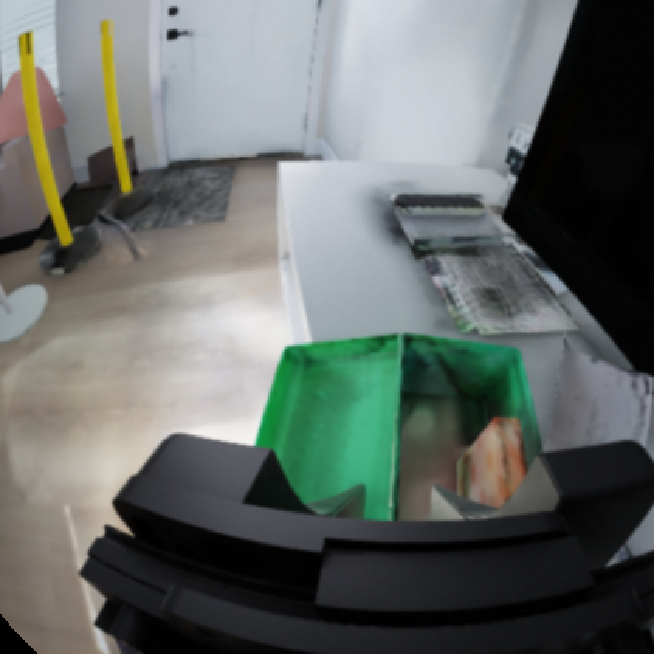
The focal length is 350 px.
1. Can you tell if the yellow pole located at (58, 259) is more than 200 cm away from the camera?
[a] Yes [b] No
[b]
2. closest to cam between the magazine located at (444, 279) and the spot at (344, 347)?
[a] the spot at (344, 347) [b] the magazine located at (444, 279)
[a]
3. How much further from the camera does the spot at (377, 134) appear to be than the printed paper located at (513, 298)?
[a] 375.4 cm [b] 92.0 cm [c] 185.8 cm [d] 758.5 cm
[b]
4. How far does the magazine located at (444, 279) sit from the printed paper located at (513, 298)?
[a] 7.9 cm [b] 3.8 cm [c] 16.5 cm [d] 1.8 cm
[a]
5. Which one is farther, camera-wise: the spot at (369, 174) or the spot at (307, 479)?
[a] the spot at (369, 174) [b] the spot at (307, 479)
[a]
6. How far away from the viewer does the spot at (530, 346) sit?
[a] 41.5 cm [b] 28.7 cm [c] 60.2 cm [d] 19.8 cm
[b]
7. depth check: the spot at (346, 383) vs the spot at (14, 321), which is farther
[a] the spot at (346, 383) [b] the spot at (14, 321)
[b]
